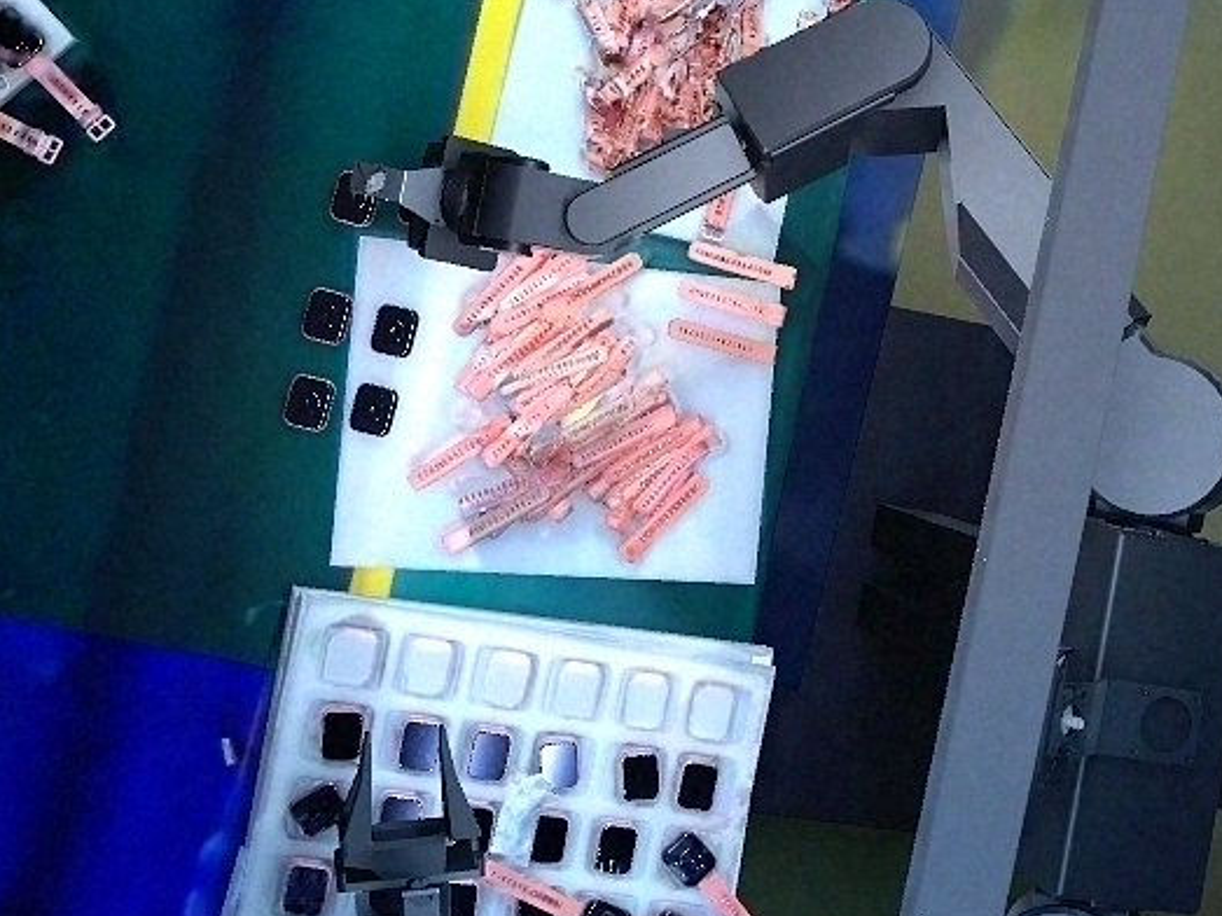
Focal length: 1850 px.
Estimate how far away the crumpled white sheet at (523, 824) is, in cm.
155.8
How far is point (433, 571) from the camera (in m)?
1.608
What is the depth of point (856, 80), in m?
1.413
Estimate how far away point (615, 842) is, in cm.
160.2
